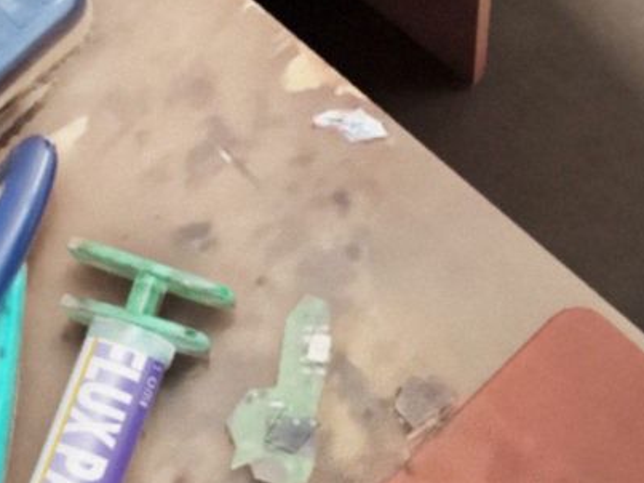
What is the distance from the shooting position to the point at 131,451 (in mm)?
309

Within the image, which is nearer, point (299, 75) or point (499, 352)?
point (499, 352)

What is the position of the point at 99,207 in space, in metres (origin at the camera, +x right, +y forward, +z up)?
(-0.051, 0.337, 0.008)

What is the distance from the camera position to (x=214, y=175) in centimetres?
33.8

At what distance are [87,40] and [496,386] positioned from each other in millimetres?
125

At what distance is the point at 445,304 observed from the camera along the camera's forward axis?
327 millimetres

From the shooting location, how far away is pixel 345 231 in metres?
0.333

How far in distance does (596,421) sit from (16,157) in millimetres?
137

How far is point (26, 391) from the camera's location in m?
0.325

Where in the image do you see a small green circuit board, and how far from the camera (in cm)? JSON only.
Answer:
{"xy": [277, 456], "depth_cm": 31.5}

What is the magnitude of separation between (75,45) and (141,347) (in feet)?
0.269

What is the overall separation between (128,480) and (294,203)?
0.072m

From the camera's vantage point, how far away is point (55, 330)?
1.078 feet

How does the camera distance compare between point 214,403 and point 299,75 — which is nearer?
point 214,403

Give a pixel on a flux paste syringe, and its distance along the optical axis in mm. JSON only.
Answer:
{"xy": [71, 469], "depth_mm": 300}

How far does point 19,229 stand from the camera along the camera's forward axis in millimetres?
317

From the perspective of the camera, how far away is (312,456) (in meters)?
0.315

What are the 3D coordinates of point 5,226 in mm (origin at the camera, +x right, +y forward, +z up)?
(-68, 316, 3)

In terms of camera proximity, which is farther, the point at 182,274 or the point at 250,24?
the point at 250,24
